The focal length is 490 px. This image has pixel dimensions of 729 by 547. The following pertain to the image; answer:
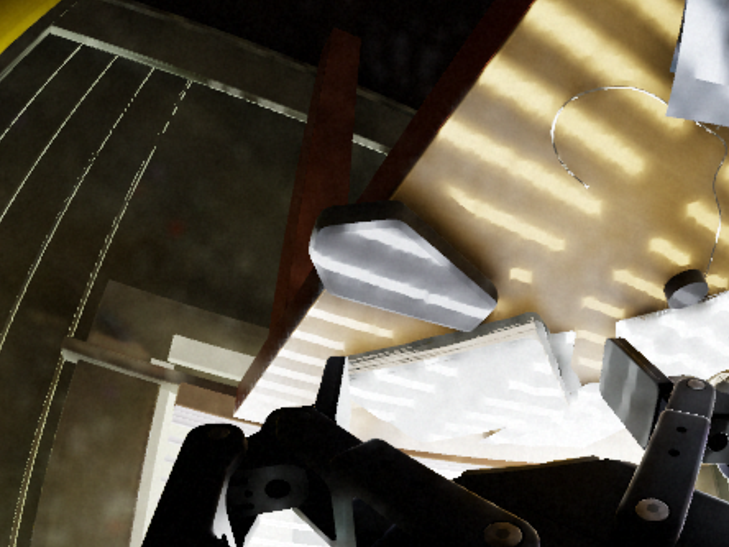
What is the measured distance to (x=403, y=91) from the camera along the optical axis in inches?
38.96

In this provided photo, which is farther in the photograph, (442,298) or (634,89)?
(442,298)

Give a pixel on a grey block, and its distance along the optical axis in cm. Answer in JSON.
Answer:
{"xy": [427, 273], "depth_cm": 25.3}

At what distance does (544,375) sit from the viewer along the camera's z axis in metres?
0.34

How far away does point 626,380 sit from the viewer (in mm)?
133

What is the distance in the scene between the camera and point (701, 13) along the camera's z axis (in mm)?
130

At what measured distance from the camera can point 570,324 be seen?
324 mm

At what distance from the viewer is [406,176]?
224 millimetres

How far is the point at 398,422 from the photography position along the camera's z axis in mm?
421

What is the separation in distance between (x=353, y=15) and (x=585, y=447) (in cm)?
83.1

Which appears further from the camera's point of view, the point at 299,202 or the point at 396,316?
the point at 299,202

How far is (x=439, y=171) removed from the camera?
22.0 cm

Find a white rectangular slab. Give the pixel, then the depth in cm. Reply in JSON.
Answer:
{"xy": [508, 353], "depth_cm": 31.8}

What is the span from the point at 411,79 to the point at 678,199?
0.83m

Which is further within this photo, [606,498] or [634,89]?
[634,89]

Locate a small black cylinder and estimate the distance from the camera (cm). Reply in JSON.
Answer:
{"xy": [678, 296], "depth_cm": 27.8}

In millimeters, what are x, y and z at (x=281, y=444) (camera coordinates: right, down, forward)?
(-19, 40, 109)

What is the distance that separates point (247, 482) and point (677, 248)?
0.892 ft

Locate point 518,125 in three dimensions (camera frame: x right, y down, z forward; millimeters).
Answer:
(65, -63, 197)

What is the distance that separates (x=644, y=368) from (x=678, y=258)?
18.7 cm
